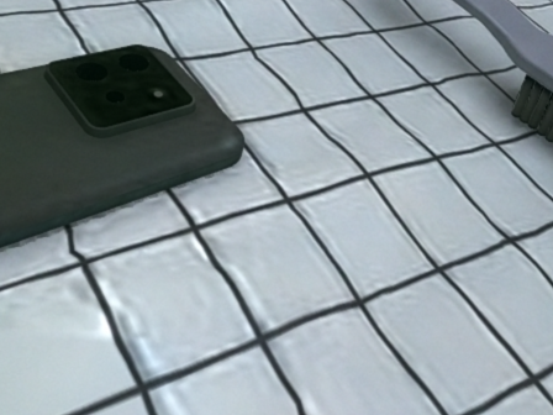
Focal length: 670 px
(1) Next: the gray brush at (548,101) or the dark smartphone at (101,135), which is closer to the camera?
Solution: the dark smartphone
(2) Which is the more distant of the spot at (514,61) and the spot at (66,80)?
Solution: the spot at (514,61)
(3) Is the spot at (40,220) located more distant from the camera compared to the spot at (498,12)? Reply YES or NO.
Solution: NO
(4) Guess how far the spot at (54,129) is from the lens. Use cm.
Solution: around 23.5 centimeters
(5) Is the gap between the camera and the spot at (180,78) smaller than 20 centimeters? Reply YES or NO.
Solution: NO
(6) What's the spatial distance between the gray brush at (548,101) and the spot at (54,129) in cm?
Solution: around 21.5 centimeters
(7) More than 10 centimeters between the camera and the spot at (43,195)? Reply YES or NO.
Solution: YES
